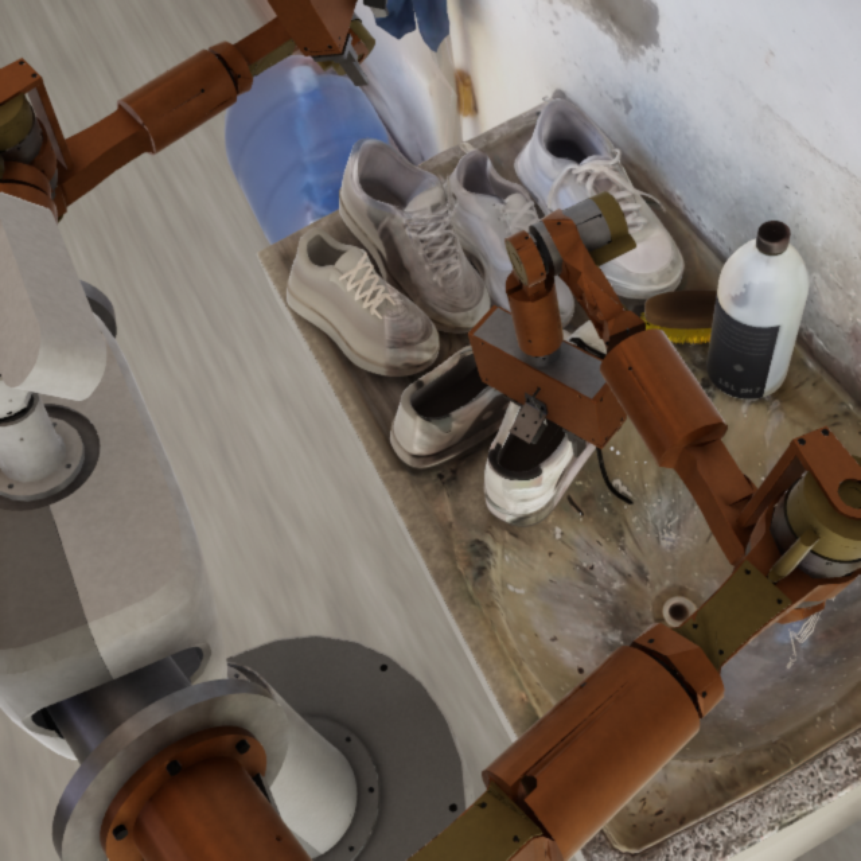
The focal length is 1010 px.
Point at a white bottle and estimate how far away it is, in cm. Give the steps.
Pixel: (762, 365)
Edges: (714, 312), (799, 327)
Apparent size = sqrt((799 - 714)^2 + (327 - 312)^2) = 86 px
Real size ≈ 9.0 cm
Distance = focal length * real size / apparent size = 1010 * 9.0 / 86 = 105.7 cm
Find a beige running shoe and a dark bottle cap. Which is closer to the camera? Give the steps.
Beige running shoe: pixel (389, 319), depth ≈ 128.2 cm
Dark bottle cap: pixel (778, 233), depth ≈ 101.6 cm
Compare the depths: 101.6 < 128.2
Answer: dark bottle cap
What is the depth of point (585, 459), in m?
1.181
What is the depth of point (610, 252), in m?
0.848
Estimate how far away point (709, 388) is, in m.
1.219
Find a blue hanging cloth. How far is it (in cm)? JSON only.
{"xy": [427, 22], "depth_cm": 165.0}
